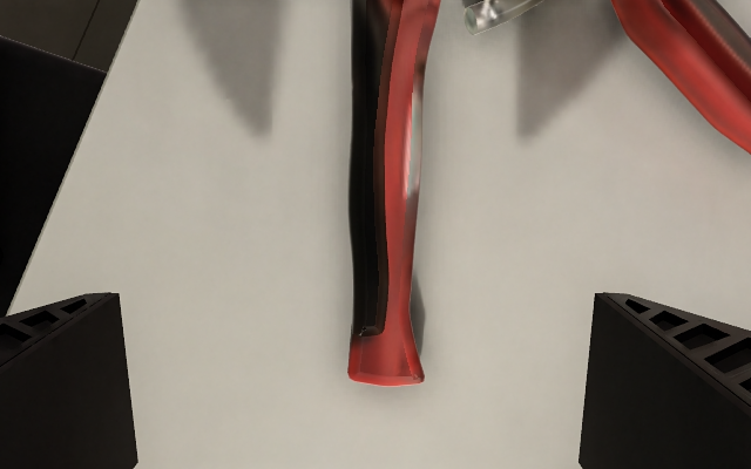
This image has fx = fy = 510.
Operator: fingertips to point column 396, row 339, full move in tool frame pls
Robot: Right: 0.3 inches, then down: 0.5 inches, then forward: 1.5 inches
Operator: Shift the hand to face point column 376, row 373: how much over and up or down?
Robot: Right: 0.1 inches, then down: 0.8 inches
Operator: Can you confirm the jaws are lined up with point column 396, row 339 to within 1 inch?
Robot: Yes
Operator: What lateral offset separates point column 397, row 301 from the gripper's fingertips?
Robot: Right: 0.3 inches
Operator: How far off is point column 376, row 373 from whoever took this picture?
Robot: 4.7 inches
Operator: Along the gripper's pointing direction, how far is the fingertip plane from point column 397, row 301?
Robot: 1.5 inches
